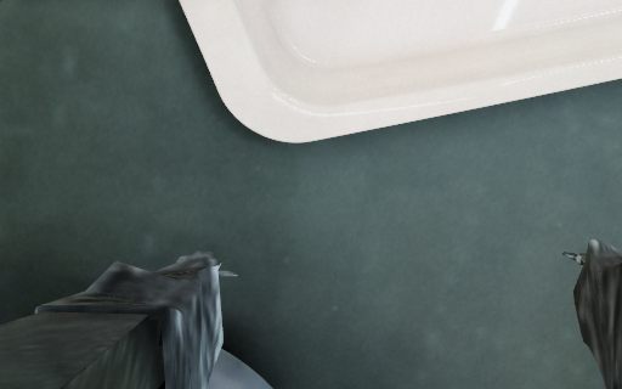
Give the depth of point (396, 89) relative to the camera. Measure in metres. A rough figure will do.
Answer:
0.17 metres
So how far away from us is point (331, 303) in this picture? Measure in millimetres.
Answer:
214 millimetres
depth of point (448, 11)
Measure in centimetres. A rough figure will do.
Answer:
17 centimetres
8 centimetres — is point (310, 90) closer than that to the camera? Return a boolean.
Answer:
false
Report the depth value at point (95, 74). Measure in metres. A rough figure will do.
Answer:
0.18 metres
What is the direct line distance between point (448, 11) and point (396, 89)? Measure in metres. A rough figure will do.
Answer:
0.02 metres
